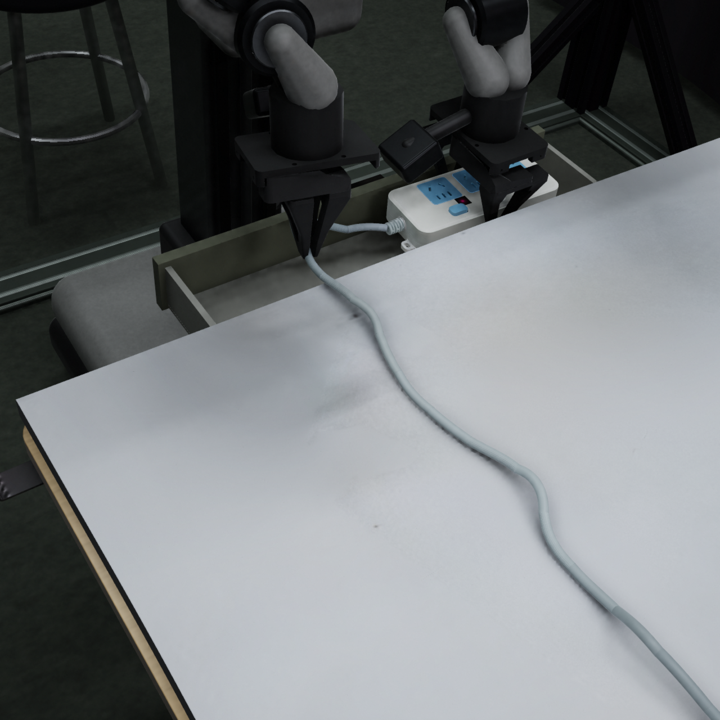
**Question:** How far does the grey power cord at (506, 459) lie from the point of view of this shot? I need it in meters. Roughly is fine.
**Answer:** 0.7 metres

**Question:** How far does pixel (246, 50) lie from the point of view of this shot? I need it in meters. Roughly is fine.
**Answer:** 0.7 metres

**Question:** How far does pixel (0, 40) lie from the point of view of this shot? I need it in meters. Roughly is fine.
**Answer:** 2.3 metres

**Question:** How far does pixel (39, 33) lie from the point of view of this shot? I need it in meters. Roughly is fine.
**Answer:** 2.3 metres

